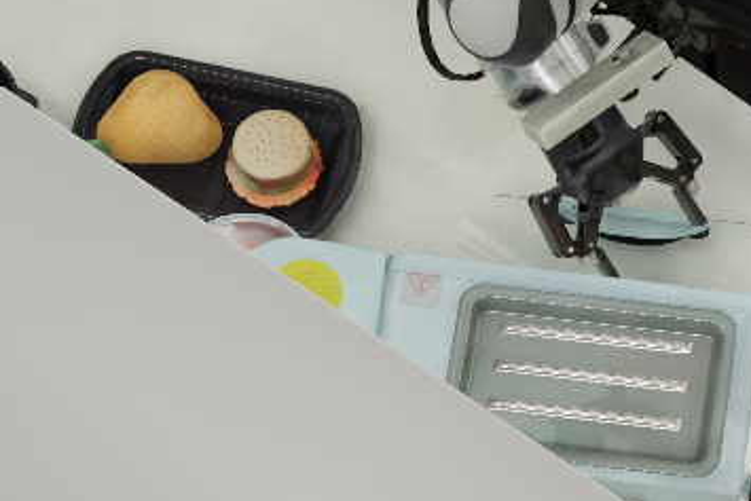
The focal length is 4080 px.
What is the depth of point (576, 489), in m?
1.65
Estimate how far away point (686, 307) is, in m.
3.36
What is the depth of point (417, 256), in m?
3.38
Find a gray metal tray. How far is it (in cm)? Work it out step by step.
Position in the image: (671, 375)
Edge pixels: (448, 364), (727, 397)
Size in the image = √((727 - 448)² + (397 - 364)²) = 281 px
Actual size ≈ 23.0 cm
Depth = focal length · actual size / size in the image = 4080 · 23.0 / 281 = 334.0 cm
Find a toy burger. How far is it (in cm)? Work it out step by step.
Position in the image: (278, 178)
Edge pixels: (275, 109), (275, 206)
Size in the image = 206 - 109 = 97 px
Actual size ≈ 8.6 cm
Depth = focal length · actual size / size in the image = 4080 · 8.6 / 97 = 361.7 cm
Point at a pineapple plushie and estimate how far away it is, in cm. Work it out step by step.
Position in the image: (155, 100)
Edge pixels: (118, 99), (206, 158)
Size in the image = √((206 - 118)² + (158 - 99)²) = 106 px
Actual size ≈ 9.4 cm
Depth = focal length · actual size / size in the image = 4080 · 9.4 / 106 = 361.8 cm
